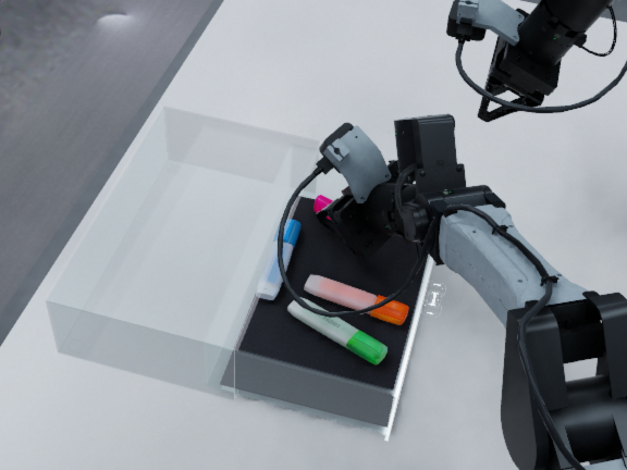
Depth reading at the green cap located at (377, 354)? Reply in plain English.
It's 1.00 m away.
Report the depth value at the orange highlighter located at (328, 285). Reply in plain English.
1.06 m, roughly.
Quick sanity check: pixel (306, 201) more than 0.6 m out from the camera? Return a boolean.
true
